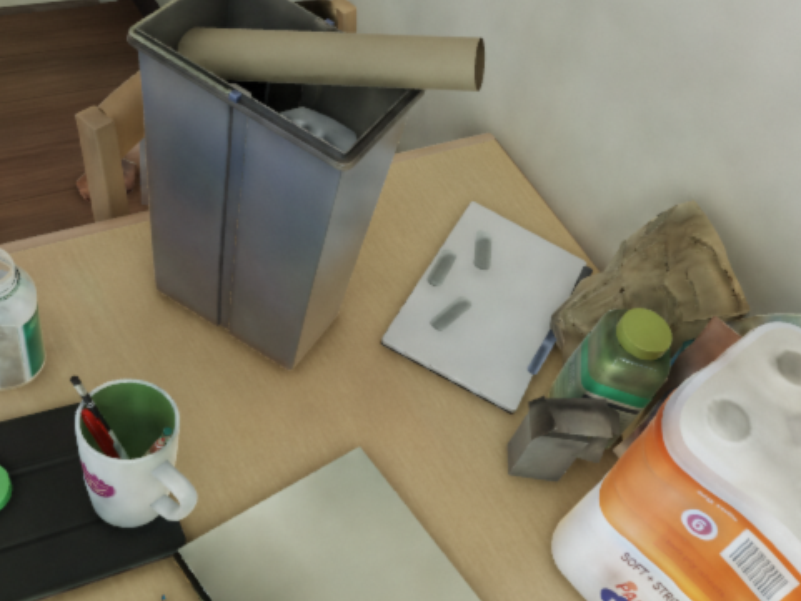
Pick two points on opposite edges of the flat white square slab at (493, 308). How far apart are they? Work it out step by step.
True size ~ 19.3 cm
Opposite edges: (424, 271), (554, 341)
Size in the image = sqrt((554 - 424)**2 + (341 - 271)**2) = 148 px
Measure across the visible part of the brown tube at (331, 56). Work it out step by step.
True size ~ 4.6 cm
Opposite edges: (330, 84), (332, 31)
Size in the image = sqrt((332 - 330)**2 + (84 - 31)**2) = 53 px
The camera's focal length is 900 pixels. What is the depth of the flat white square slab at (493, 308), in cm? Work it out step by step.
Depth = focal length * true size / size in the image = 900 * 19.3 / 148 = 117.4 cm
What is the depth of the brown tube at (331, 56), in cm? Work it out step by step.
Depth = focal length * true size / size in the image = 900 * 4.6 / 53 = 78.1 cm
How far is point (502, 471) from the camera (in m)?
1.068
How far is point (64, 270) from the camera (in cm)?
104.0
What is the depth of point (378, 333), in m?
1.125
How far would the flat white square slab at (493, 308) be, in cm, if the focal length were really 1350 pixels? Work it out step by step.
Depth = focal length * true size / size in the image = 1350 * 19.3 / 148 = 176.0 cm
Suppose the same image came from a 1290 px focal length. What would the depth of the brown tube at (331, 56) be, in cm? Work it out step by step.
Depth = focal length * true size / size in the image = 1290 * 4.6 / 53 = 112.0 cm
